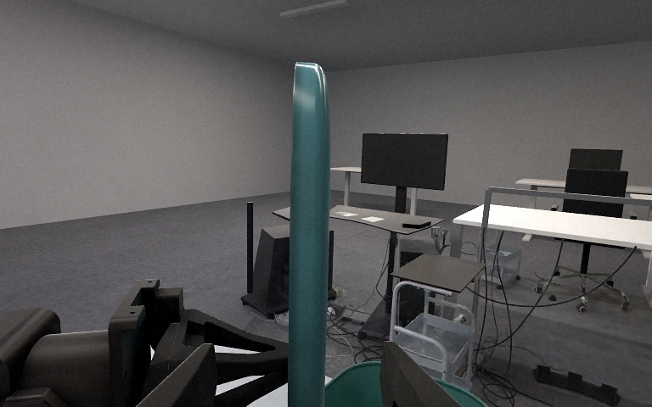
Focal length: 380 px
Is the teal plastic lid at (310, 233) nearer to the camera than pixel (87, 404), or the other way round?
the teal plastic lid at (310, 233)
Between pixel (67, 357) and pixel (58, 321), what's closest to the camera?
pixel (67, 357)
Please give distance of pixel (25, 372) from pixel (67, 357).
0.7 inches
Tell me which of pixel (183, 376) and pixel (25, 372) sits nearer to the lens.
pixel (183, 376)
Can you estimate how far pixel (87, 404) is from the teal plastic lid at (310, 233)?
7.0 inches
